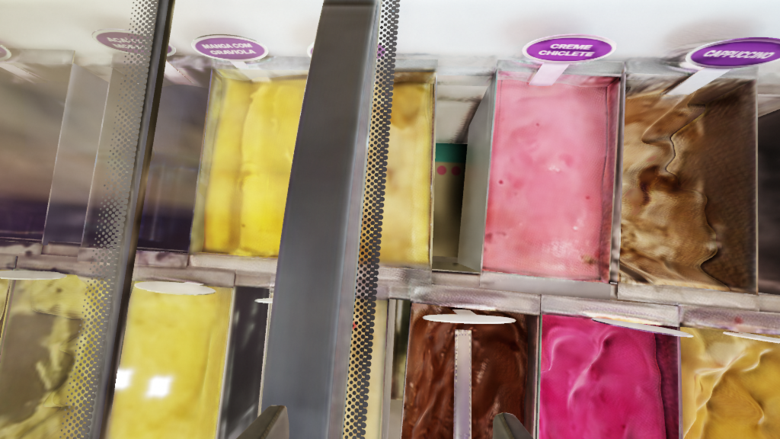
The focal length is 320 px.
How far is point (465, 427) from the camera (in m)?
0.291
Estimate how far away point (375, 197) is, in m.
0.187
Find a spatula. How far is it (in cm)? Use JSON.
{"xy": [461, 352], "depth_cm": 31.0}
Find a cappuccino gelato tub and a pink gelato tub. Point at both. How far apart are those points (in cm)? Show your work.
Cappuccino gelato tub: at (709, 227), depth ≈ 32.6 cm
Pink gelato tub: at (569, 119), depth ≈ 31.6 cm
Offset in the image plane ≈ 18.5 cm
Depth offset = 32.6 − 31.6 = 1.0 cm
Total distance = √(offset in the image plane² + depth offset²) = √(18.5² + 1.0²) = 18.5 cm
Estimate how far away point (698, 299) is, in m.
0.279
